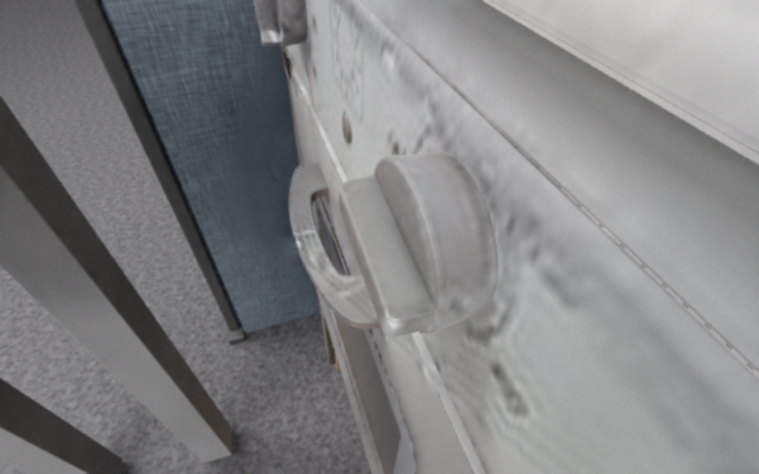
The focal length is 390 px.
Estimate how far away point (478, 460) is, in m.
0.111
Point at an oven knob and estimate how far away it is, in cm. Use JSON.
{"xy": [441, 217], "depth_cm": 7.3}
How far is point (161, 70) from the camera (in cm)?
37.5
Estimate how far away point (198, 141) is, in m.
0.435
